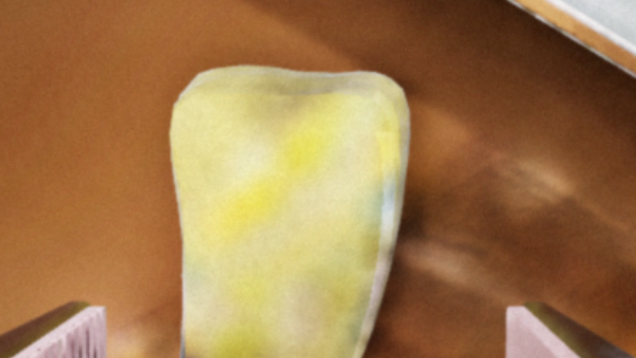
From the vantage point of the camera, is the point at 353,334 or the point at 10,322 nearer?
the point at 353,334

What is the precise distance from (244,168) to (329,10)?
0.050m

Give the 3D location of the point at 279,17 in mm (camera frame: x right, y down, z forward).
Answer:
(-10, -43, 236)

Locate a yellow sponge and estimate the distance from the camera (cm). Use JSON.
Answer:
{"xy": [290, 237], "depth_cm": 22.9}

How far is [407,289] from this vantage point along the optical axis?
26.3 cm

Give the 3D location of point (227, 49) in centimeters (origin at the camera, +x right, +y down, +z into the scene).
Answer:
(-2.5, -3.5, 23.9)

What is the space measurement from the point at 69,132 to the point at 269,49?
62mm

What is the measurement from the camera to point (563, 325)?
134 mm

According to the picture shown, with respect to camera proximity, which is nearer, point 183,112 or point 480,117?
point 183,112

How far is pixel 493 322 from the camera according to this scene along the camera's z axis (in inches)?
10.50

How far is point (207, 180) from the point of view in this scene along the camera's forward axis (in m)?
0.224

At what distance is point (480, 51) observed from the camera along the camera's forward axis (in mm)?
238

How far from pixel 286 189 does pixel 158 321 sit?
0.074 metres

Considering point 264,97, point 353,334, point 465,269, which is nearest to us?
point 264,97

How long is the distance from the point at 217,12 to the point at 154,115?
0.035m

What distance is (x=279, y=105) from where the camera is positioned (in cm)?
21.7

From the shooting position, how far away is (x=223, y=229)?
0.228m

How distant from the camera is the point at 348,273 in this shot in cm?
23.2
